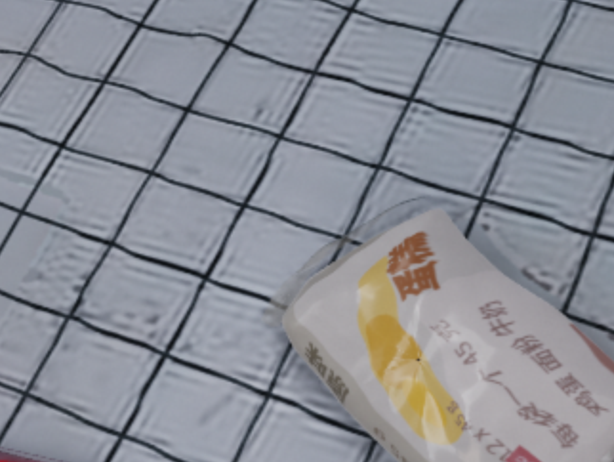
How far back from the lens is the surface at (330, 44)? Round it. 46 centimetres
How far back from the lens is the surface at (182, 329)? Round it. 40 centimetres
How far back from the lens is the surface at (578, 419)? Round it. 33 centimetres
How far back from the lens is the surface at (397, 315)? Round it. 35 centimetres
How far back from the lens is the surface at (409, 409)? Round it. 33 centimetres
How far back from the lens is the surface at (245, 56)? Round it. 46 centimetres
